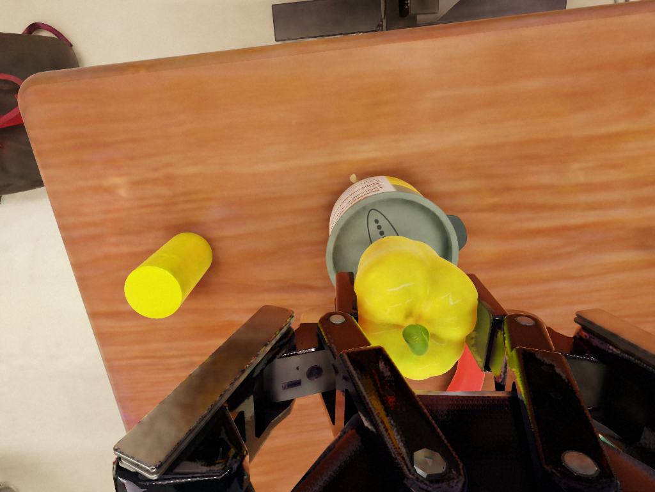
(1) Do you need to move left to be aligned with the yellow block at (167, 275)?
Solution: Yes.
(2) Along the gripper's pointing direction, how far is the fingertip plane from the yellow block at (167, 275)? Reply in plain English.
Solution: Projected onto the approach axis, the distance from the fingertips to the yellow block at (167, 275) comes to 3.3 cm.
